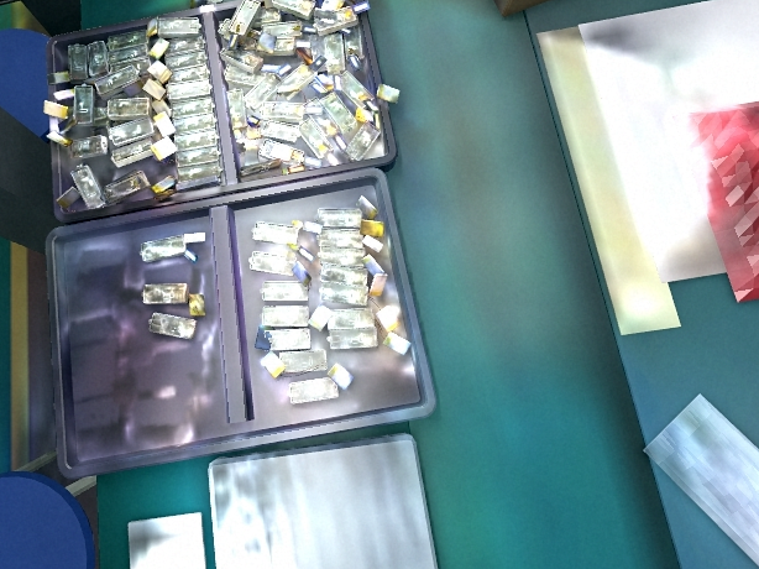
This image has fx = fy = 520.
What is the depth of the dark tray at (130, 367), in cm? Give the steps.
Physical size ≈ 46.8 cm
Edges: (50, 354), (412, 290)
Size in pixels = √((412 − 50)² + (354 − 290)²) = 368 px
Depth = focal length × physical size ÷ size in pixels = 520 × 46.8 ÷ 368 = 66.1 cm
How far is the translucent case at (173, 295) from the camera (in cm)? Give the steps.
Physical size ≈ 8.4 cm
Edges: (144, 288), (205, 303)
Size in pixels = √((205 − 144)² + (303 − 288)²) = 63 px
Depth = focal length × physical size ÷ size in pixels = 520 × 8.4 ÷ 63 = 69.3 cm
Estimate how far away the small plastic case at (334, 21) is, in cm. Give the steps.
Physical size ≈ 6.8 cm
Edges: (319, 34), (357, 3)
Size in pixels = √((357 − 319)² + (34 − 3)²) = 49 px
Depth = focal length × physical size ÷ size in pixels = 520 × 6.8 ÷ 49 = 72.2 cm
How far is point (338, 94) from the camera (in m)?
0.732
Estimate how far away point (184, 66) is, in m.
0.751
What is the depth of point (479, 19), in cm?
75.8
